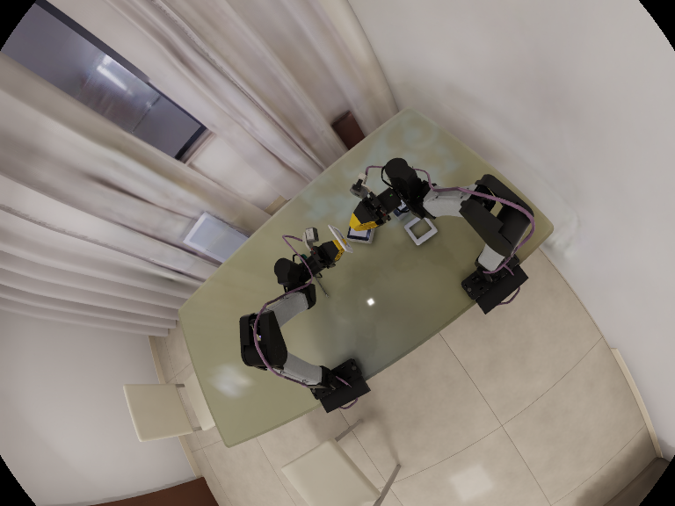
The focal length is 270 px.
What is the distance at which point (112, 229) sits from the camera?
1236 mm

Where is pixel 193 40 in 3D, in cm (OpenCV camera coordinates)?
(-66.2, -97.8, 85.3)

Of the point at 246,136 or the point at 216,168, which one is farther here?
the point at 216,168

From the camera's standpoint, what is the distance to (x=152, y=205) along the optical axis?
148.2 cm

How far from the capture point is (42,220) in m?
0.88

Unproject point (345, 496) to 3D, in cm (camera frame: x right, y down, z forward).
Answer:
(4.1, 119.8, 95.1)

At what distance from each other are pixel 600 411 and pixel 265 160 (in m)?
2.70

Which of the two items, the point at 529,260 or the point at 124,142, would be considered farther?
the point at 529,260

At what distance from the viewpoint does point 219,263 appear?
2.19m

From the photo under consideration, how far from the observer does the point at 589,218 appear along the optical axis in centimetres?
74.5

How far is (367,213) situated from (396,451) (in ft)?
4.92

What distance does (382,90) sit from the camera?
5.264 feet

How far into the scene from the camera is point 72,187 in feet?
3.30

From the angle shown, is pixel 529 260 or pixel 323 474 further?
pixel 529 260

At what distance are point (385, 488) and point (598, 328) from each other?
1491mm

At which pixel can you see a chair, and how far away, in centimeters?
(322, 468), 104.7 centimeters

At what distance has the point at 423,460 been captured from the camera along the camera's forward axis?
48.79 inches

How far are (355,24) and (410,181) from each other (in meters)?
1.27
